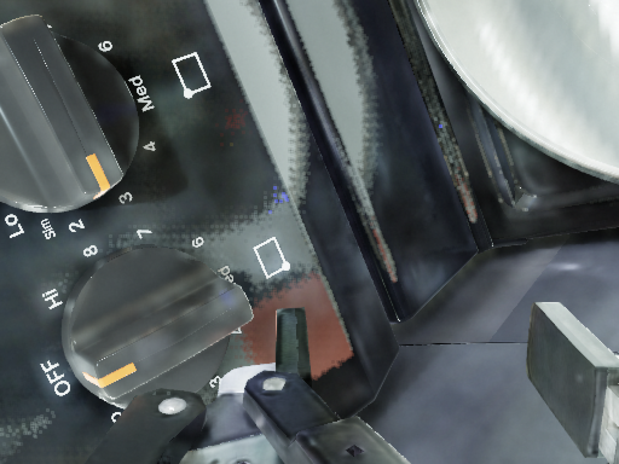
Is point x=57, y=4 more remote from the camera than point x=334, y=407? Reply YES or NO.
NO
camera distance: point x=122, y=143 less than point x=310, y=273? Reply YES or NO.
YES
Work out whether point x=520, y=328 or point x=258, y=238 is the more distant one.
point x=520, y=328
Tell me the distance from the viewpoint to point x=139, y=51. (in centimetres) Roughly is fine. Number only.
21
